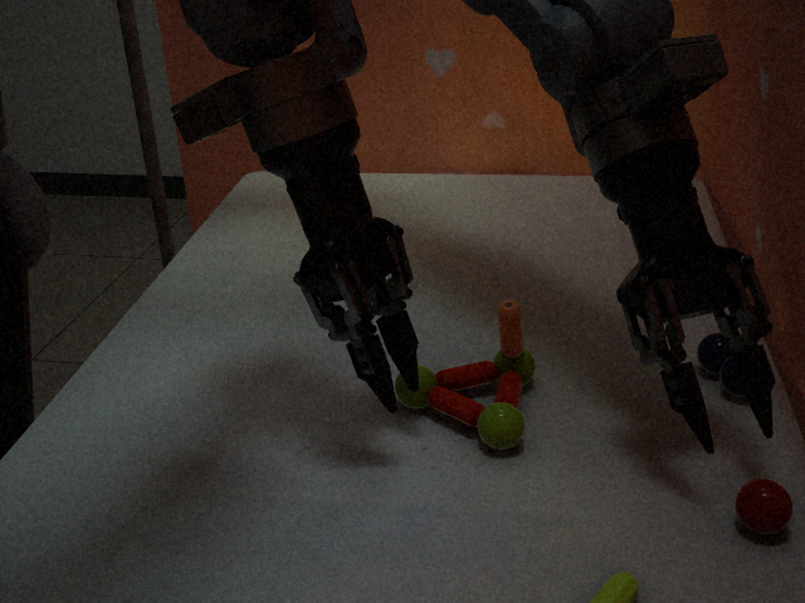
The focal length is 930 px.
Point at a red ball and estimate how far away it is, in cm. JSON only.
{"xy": [774, 511], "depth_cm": 57.7}
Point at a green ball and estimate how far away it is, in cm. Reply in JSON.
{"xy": [503, 417], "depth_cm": 66.8}
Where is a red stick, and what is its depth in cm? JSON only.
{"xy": [476, 371], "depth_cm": 74.0}
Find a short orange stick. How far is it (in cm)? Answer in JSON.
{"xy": [510, 348], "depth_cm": 73.0}
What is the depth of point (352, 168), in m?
0.617
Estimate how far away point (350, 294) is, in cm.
60.6
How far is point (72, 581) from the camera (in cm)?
58.4
